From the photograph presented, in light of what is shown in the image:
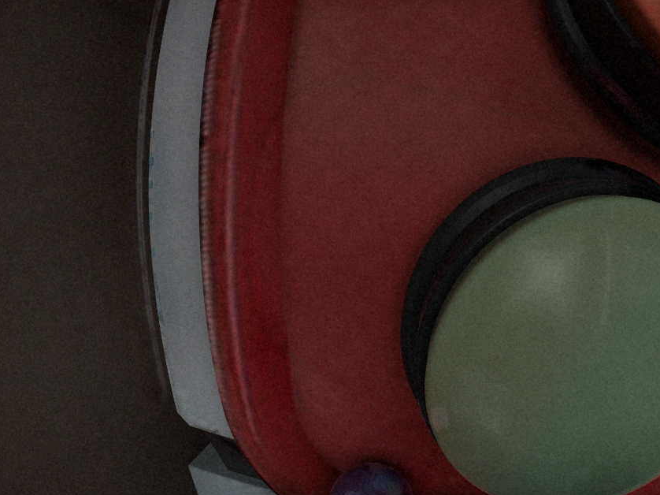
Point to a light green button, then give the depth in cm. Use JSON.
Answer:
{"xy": [524, 305], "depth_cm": 5.2}

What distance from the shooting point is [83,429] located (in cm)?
10.8

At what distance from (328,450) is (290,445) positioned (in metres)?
0.01

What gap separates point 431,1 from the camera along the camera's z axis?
3.25 inches

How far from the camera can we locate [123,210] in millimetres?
133

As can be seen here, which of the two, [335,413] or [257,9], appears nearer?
[257,9]

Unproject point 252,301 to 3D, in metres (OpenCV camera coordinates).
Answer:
(-0.022, 0.015, 0.104)

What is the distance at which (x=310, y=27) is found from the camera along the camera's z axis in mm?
94

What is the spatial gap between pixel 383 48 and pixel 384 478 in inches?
4.68

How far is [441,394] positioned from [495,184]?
0.150ft

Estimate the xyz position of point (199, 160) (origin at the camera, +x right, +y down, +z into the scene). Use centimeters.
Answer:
(-3.5, -2.3, 9.5)

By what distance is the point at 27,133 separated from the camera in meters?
0.09

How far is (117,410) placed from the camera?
0.414ft

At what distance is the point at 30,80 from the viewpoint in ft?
0.28

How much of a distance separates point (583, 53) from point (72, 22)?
0.506 feet

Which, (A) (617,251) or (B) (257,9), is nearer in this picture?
(A) (617,251)

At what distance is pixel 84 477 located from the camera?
0.337 ft
